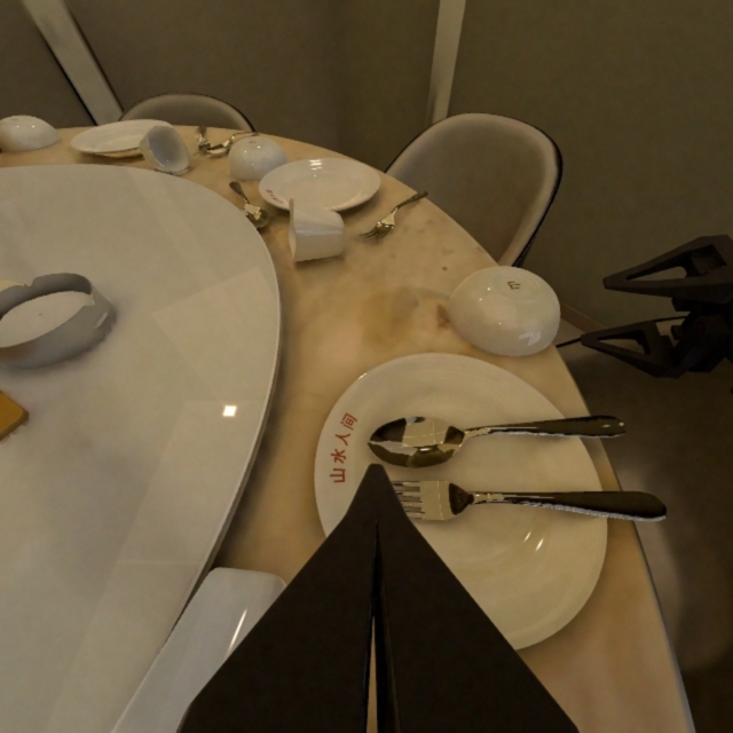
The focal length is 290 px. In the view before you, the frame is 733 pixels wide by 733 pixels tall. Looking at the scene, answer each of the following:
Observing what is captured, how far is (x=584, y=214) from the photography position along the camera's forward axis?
43.63 inches

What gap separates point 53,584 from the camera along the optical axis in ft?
0.554

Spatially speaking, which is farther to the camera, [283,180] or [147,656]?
[283,180]

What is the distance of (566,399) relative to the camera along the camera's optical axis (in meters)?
0.267

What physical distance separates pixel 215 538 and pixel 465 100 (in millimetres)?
1706

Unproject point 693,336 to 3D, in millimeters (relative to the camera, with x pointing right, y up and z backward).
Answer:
(297, 28, -263)

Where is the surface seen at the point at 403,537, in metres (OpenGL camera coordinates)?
(0.008, -0.036, -0.061)

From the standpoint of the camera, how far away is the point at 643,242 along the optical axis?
3.335ft

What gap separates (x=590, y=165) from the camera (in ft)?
3.352

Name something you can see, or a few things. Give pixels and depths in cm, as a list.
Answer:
- silver fork [432, 491]: 21.0 cm
- ashtray [53, 304]: 27.9 cm
- white plate [339, 182]: 52.1 cm
- white cup [162, 146]: 57.6 cm
- white bowl [525, 312]: 27.7 cm
- silver spoon [409, 449]: 23.0 cm

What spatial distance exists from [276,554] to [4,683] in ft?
0.445

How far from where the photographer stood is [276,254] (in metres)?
0.405

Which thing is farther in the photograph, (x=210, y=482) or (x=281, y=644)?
(x=210, y=482)

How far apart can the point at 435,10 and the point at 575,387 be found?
1682 millimetres

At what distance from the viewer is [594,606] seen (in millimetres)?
181

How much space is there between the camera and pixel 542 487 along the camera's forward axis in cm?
21.3

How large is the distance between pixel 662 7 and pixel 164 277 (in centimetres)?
136.7

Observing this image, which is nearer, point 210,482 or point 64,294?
point 210,482
